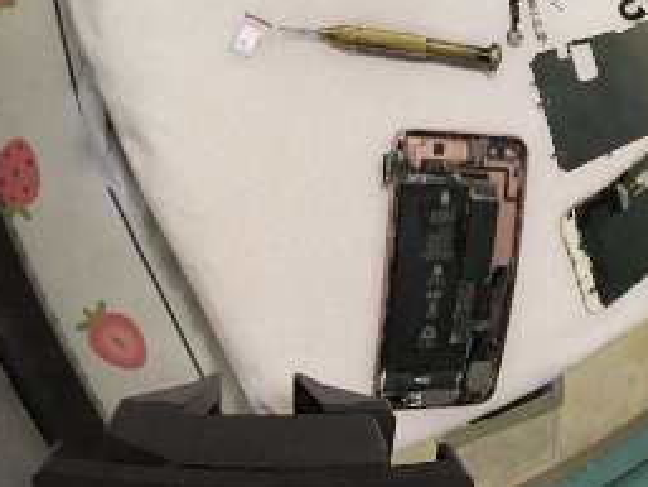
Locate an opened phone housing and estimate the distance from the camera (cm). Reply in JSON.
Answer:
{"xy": [414, 357], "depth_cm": 27.0}

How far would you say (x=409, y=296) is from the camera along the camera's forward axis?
0.857 feet

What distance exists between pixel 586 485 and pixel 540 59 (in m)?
0.599

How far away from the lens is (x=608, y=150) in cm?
26.0

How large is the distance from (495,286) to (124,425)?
0.219 meters

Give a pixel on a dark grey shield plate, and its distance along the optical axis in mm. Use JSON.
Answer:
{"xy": [636, 69], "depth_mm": 251}

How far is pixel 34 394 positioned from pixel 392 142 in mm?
293

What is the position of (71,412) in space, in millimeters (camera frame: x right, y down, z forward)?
(-185, 130, 317)

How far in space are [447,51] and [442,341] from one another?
0.156 meters

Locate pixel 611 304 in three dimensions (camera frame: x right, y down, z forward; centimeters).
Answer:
(18.9, 4.1, 28.2)

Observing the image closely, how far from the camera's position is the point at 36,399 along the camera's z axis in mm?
296

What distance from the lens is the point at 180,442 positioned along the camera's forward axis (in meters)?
0.110

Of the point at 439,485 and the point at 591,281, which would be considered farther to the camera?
the point at 591,281

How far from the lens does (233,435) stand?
114 mm

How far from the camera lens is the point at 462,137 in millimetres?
249

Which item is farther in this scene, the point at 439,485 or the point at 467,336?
the point at 467,336

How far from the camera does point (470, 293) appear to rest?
26.2cm

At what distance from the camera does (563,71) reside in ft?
0.809
